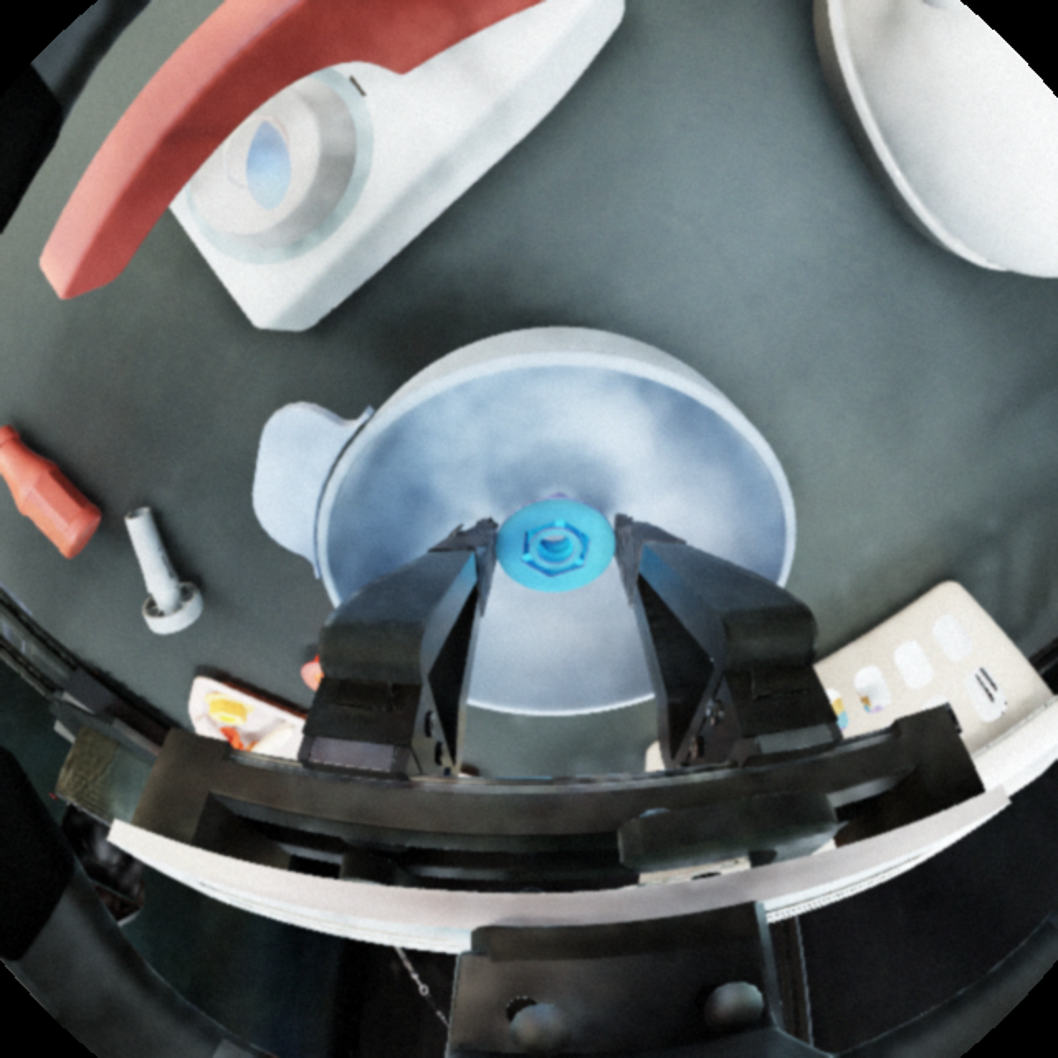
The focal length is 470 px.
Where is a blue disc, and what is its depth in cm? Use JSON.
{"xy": [587, 561], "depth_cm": 14.6}
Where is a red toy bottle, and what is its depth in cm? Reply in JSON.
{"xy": [66, 524], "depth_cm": 14.2}
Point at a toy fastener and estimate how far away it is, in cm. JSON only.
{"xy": [172, 602], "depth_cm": 17.5}
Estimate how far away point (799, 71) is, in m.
0.068
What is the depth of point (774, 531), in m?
0.107
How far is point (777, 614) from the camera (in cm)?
7.5
